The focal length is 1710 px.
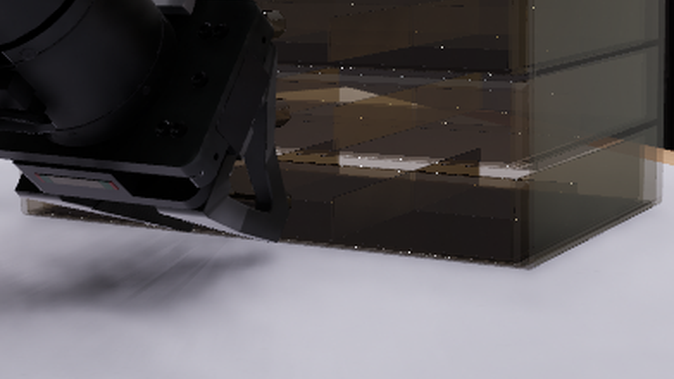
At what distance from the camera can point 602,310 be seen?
1.803ft

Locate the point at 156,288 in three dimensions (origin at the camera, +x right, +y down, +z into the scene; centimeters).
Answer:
(-6.3, 3.4, 59.1)

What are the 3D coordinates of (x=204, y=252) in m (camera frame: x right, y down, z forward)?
(-0.050, 0.024, 0.646)

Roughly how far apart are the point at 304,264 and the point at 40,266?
9.8cm

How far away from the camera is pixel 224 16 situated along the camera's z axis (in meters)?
0.563

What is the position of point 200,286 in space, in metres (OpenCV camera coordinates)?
(-0.047, 0.034, 0.592)

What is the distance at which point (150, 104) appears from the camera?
1.816ft

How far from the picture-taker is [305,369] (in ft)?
1.611

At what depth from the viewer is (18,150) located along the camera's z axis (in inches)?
22.45

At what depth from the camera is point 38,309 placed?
22.27 inches

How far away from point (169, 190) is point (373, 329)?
0.276 feet

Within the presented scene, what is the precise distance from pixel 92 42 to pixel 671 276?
0.216 metres

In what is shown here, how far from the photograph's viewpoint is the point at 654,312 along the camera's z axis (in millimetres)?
546

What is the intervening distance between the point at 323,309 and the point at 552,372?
10.0 centimetres

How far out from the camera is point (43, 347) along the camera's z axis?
52.0cm

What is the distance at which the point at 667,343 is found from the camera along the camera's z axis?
51.1 centimetres
